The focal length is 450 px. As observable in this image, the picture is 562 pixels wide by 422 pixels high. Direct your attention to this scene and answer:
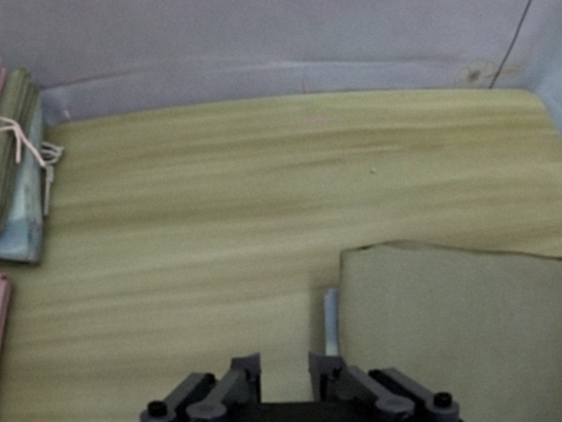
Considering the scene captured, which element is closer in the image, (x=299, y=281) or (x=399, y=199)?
(x=299, y=281)

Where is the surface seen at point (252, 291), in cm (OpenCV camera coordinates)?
(-2.5, 6.9, 38.3)

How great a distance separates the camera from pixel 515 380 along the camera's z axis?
0.266m

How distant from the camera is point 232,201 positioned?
0.424 metres

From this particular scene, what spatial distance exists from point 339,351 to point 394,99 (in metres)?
0.324

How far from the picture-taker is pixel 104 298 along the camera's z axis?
0.369 m

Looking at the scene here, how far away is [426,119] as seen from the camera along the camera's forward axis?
0.494 metres

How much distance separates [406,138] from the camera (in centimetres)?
47.8

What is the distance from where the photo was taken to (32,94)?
1.255ft

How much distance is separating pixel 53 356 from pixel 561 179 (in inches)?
22.94

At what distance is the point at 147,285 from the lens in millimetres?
378

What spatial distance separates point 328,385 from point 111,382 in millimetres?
253

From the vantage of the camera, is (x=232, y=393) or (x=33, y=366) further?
(x=33, y=366)

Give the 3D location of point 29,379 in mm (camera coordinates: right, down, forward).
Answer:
(-221, 144, 327)

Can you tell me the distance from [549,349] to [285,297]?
0.221 meters

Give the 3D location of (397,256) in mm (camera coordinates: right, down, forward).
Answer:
(85, 32, 315)

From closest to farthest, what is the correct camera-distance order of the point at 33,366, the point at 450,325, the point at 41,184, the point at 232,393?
the point at 232,393 → the point at 450,325 → the point at 33,366 → the point at 41,184

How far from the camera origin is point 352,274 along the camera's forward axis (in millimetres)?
315

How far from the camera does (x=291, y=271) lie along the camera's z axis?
394 mm

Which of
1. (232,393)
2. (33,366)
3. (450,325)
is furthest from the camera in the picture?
(33,366)

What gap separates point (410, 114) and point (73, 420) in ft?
1.536

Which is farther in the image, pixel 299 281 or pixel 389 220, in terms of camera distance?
pixel 389 220

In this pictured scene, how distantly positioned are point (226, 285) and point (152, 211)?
0.342 ft
